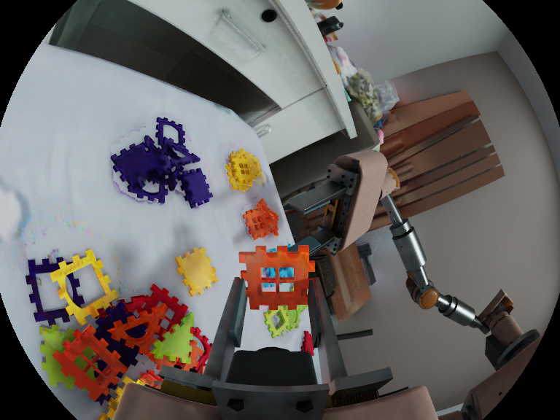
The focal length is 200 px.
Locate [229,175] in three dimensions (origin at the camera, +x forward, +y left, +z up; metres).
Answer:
(0.335, 0.087, 0.060)

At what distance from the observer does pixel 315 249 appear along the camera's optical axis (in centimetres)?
23.9

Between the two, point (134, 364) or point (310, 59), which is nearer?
point (134, 364)

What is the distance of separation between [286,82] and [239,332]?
17.01 inches

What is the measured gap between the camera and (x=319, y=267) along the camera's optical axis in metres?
1.151

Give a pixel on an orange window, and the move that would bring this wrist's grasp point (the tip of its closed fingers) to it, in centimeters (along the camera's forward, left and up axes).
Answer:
(114, 364), offset (-5.0, 12.6, -6.3)

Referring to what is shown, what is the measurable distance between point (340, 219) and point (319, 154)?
0.635 metres

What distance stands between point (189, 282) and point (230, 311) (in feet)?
0.397

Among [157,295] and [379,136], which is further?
[379,136]

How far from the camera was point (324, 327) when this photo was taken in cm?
9.3

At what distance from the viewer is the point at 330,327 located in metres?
0.093

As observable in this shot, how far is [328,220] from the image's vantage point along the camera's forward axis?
0.924 ft

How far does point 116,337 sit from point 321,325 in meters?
0.158

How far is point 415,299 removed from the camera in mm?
414

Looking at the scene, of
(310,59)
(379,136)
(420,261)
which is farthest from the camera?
(379,136)

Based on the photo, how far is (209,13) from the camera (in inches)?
6.40

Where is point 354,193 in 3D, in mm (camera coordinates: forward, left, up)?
(235, -91, 20)

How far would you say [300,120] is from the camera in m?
0.544
